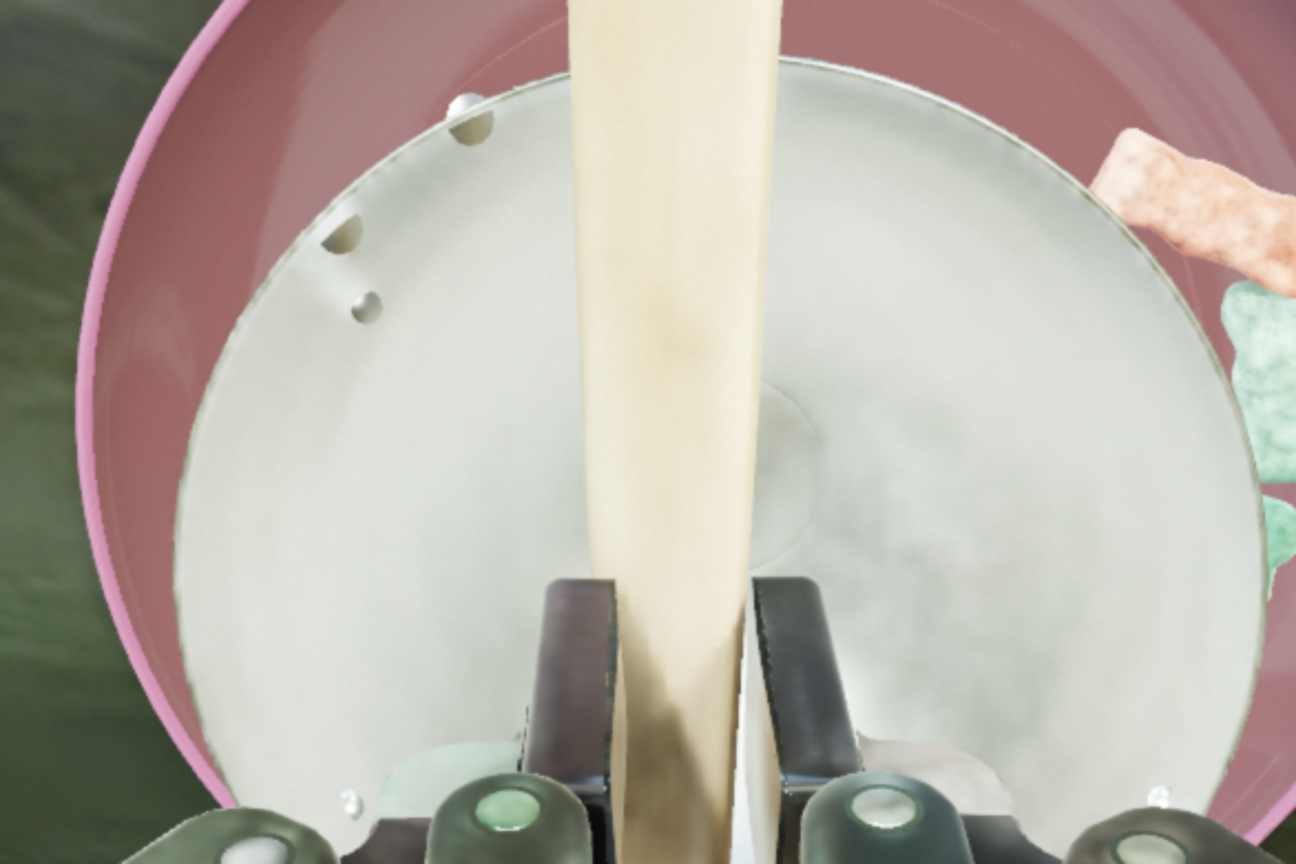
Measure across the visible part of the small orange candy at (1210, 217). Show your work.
True span ≈ 1.2 cm
Opposite edges: (1195, 255), (1231, 170)
Span in pixels = √((1231 - 1195)² + (255 - 170)²) = 92 px
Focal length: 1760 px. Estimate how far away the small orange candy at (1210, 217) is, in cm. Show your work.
Distance = focal length · true span / span in pixels = 1760 · 1.2 / 92 = 23.0 cm
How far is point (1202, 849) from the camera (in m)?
0.126
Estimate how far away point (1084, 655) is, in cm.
22.9
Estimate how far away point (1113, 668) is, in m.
0.224
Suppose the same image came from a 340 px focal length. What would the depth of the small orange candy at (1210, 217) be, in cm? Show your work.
Distance = focal length · true span / span in pixels = 340 · 1.2 / 92 = 4.4 cm
